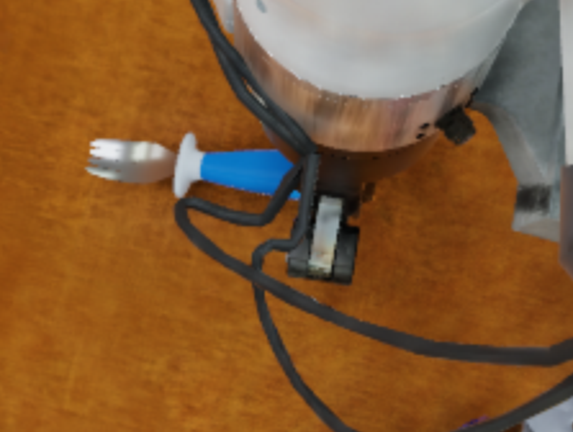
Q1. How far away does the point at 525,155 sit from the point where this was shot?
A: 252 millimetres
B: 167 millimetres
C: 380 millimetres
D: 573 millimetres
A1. C

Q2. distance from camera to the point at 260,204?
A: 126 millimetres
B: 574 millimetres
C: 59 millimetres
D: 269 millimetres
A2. B

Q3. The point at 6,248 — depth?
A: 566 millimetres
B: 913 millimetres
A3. A

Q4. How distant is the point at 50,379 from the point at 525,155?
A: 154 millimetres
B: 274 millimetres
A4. B

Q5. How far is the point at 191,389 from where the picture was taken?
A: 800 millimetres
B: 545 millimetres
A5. B

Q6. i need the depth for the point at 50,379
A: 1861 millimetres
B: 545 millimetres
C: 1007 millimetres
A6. B

